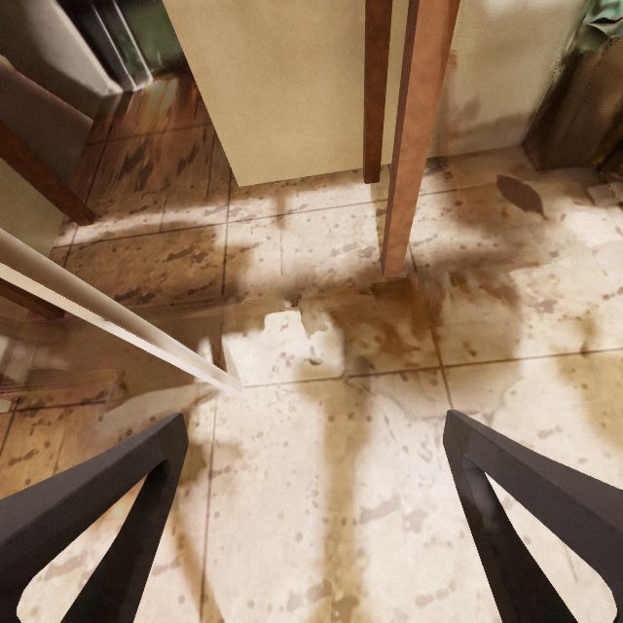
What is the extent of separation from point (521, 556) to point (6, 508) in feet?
0.371

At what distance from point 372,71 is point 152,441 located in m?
0.859

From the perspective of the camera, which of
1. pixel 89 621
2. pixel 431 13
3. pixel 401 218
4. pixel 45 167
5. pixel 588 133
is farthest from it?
pixel 45 167

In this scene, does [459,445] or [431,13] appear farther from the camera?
[431,13]

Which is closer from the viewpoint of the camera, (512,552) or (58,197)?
(512,552)

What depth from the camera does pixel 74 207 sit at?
996mm

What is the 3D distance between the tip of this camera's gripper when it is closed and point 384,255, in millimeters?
701

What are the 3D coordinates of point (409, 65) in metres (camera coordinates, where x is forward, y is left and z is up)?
(0.409, -0.123, 0.308)

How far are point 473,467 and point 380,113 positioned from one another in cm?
88.9

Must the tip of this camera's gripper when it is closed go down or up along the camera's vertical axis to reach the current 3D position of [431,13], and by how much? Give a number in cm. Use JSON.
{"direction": "up", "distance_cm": 36.7}

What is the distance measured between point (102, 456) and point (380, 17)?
2.753ft

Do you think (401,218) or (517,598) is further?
(401,218)

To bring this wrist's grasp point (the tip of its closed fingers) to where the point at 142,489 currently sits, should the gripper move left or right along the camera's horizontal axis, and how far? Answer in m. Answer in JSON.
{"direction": "left", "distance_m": 0.051}

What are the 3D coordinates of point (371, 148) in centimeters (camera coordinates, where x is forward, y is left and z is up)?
(88.3, -16.2, 44.2)

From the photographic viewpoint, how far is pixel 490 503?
91 millimetres

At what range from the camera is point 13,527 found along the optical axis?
5.3 centimetres

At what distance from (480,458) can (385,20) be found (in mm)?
825

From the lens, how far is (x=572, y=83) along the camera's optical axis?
76.2 cm

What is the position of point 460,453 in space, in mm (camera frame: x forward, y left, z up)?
(99, -45, -43)

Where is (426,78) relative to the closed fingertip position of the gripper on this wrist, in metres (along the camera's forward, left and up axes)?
(0.304, -0.146, 0.337)

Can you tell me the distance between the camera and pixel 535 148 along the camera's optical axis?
91.8cm

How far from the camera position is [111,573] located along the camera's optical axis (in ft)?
0.267

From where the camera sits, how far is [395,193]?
58.4cm

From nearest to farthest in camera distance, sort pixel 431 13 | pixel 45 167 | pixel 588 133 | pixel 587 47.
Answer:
1. pixel 431 13
2. pixel 587 47
3. pixel 588 133
4. pixel 45 167

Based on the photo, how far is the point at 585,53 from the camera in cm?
71.8

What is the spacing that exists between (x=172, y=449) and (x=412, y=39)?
490 mm

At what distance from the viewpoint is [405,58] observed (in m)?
0.422
